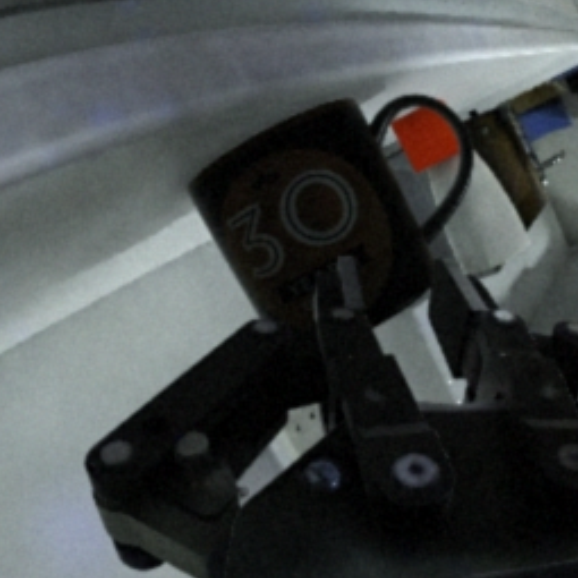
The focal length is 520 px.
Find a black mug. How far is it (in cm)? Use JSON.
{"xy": [338, 202], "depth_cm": 20.2}
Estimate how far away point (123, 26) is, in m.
0.145
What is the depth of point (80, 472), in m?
0.605
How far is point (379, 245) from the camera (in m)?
0.208
